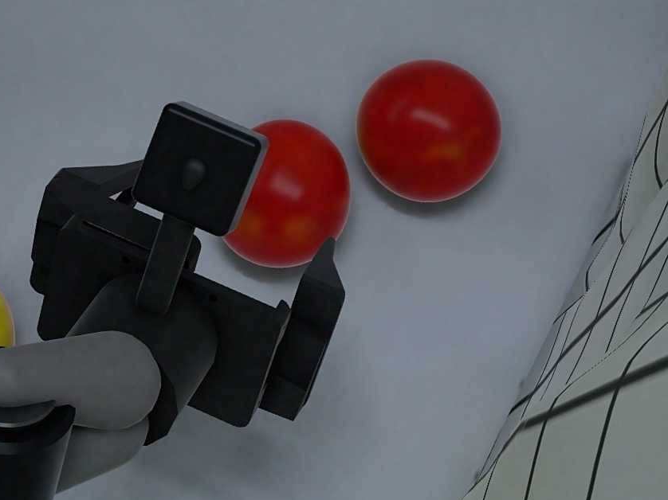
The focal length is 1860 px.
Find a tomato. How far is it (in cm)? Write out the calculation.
Location: (450, 114)
Edge pixels: (377, 78), (479, 181)
Apparent size = √((479 − 377)² + (181 − 78)²) = 145 px
True size ≈ 7.3 cm
Distance from the camera = focal length × true size ÷ apparent size = 1860 × 7.3 ÷ 145 = 93.6 cm
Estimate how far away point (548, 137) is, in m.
0.970
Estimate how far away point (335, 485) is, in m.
0.943
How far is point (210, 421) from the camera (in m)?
0.948
